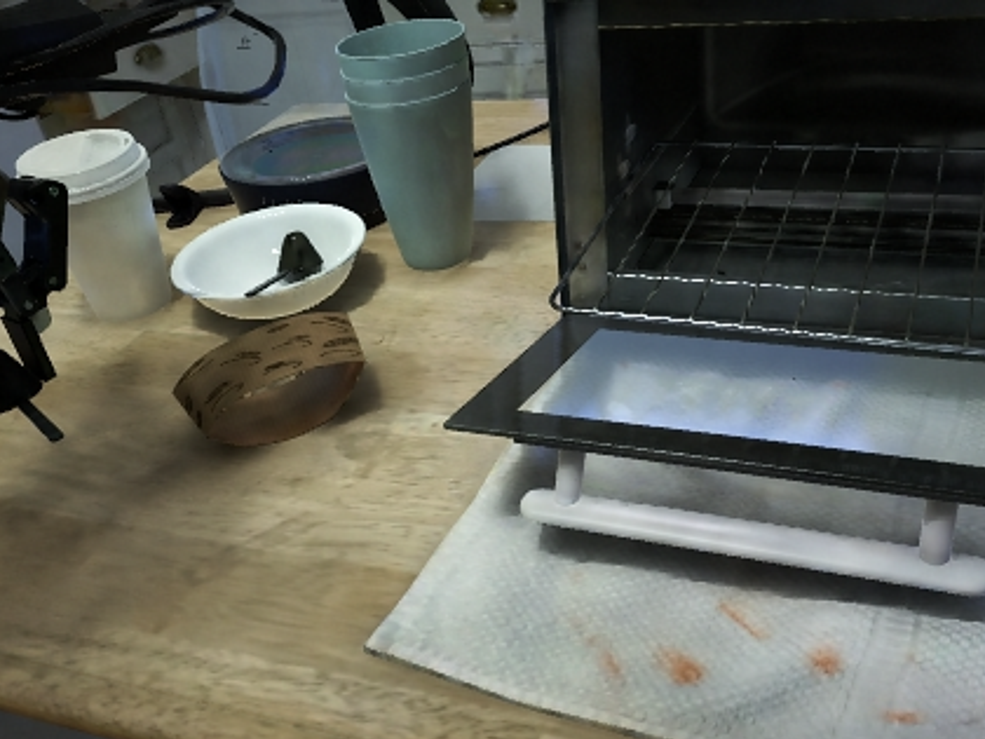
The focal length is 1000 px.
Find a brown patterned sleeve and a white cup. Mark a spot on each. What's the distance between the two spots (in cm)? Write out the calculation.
Brown patterned sleeve: pixel (226, 416), depth ≈ 60.1 cm
White cup: pixel (116, 270), depth ≈ 71.5 cm
Difference in the image plane ≈ 15.4 cm
Depth difference = 71.5 - 60.1 = 11.4 cm
Straight-line distance = √(difference in the image plane² + depth difference²) = √(15.4² + 11.4²) = 19.2 cm
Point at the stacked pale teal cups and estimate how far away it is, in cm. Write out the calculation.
Pixel: (369, 62)
Opposite edges: (338, 59), (466, 41)
Size in the image = √((466 - 338)² + (59 - 41)²) = 129 px
True size ≈ 8.5 cm
Depth = focal length · true size / size in the image = 1000 · 8.5 / 129 = 65.9 cm
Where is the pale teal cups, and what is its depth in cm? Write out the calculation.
Pixel: (399, 141)
Opposite edges: (373, 184), (473, 167)
Size in the image = √((473 - 373)² + (184 - 167)²) = 101 px
True size ≈ 7.2 cm
Depth = focal length · true size / size in the image = 1000 · 7.2 / 101 = 71.3 cm
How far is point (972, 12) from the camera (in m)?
0.461
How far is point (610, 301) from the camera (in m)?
0.605
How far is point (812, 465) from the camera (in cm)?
41.0
